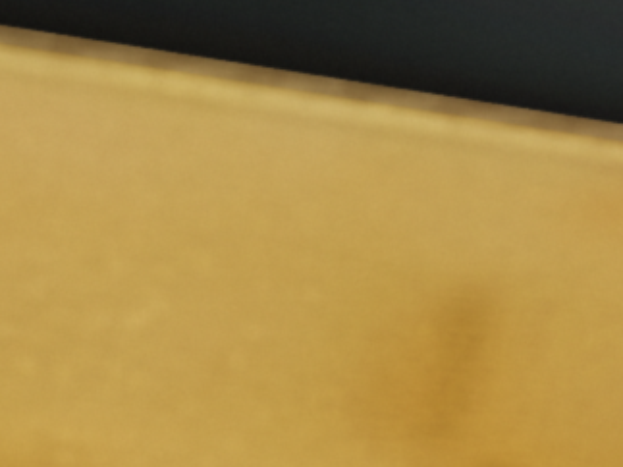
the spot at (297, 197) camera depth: 0.170 meters.
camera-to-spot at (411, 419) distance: 0.181 meters.
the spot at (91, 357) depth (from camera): 0.176 meters.
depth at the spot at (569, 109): 0.179 meters.
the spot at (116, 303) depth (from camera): 0.173 meters.
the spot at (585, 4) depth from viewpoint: 0.175 meters.
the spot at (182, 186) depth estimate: 0.169 meters.
